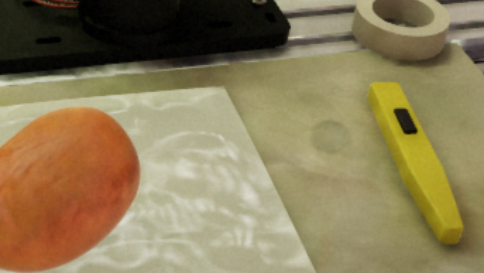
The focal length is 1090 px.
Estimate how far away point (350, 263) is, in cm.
54.3
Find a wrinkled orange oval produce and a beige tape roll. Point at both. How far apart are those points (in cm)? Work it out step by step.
Wrinkled orange oval produce: pixel (85, 152), depth ~ 49.9 cm
Beige tape roll: pixel (367, 26), depth ~ 68.9 cm
Offset in the image plane ~ 18.2 cm
Depth offset = 68.9 - 49.9 = 19.0 cm
Straight-line distance = sqrt(offset in the image plane**2 + depth offset**2) = sqrt(18.2**2 + 19.0**2) = 26.3 cm
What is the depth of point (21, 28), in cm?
66.3
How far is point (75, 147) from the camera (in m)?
0.499
